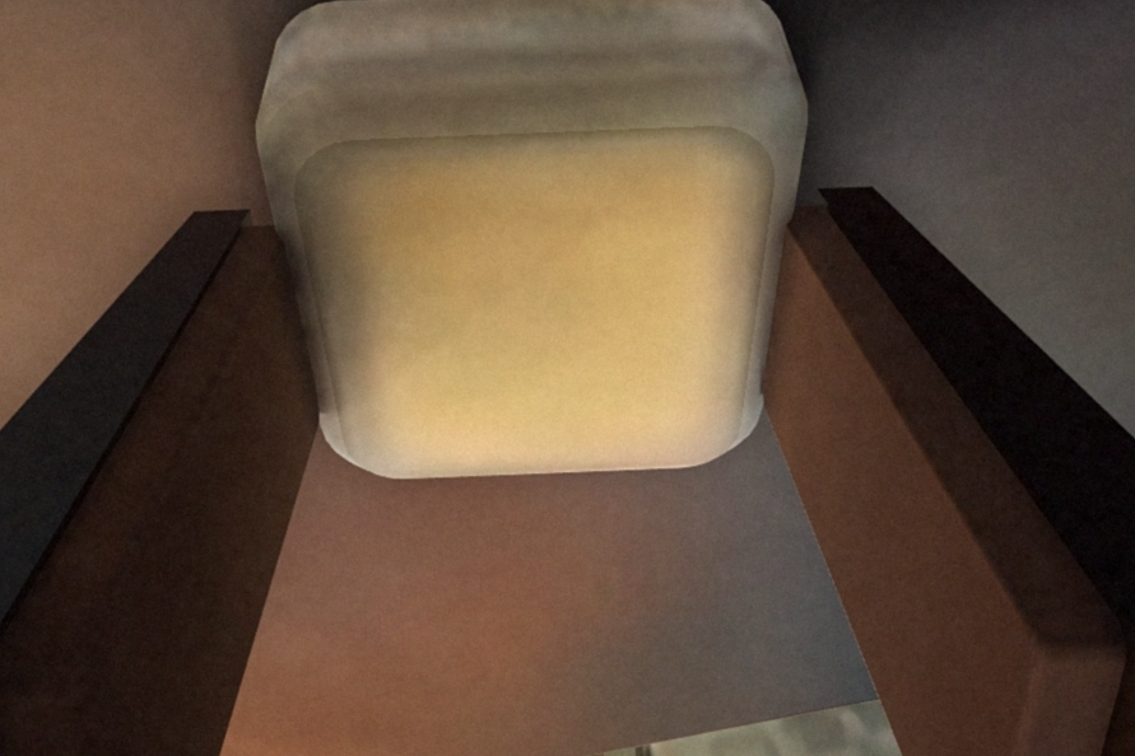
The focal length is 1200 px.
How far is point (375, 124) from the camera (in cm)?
6.9
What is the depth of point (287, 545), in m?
0.127
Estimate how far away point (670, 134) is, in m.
0.069
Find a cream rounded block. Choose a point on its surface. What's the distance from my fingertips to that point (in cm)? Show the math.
Where the fingertips would meet: at (538, 315), depth ≈ 8.3 cm
Cream rounded block: at (482, 255), depth ≈ 7.4 cm
Forward = object depth - fingertip depth = 7.4 - 8.3 = -0.9 cm
Right of the fingertips ≈ -0.3 cm
Down from the fingertips ≈ -0.3 cm
Total distance = √(forward² + right² + down²) = √((-0.9)² + (-0.3)² + (-0.3)²) = 1.0 cm
